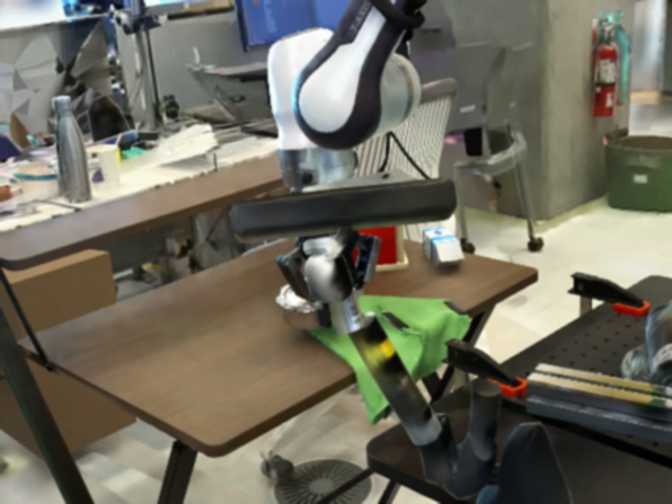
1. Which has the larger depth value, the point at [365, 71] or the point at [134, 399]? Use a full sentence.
In this photo, of the point at [365, 71] and the point at [134, 399], the more distant one is the point at [134, 399].
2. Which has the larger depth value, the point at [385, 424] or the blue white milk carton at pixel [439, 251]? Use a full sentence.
In this photo, of the point at [385, 424] and the blue white milk carton at pixel [439, 251], the more distant one is the point at [385, 424].
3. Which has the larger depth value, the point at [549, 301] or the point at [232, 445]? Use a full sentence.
In this photo, of the point at [549, 301] and the point at [232, 445], the more distant one is the point at [549, 301].
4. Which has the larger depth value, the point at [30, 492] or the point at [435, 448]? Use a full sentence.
In this photo, of the point at [30, 492] and the point at [435, 448], the more distant one is the point at [30, 492].
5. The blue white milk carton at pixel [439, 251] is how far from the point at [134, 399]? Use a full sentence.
Measured point to point, the point at [134, 399] and the blue white milk carton at pixel [439, 251] are 1.8 ft apart.
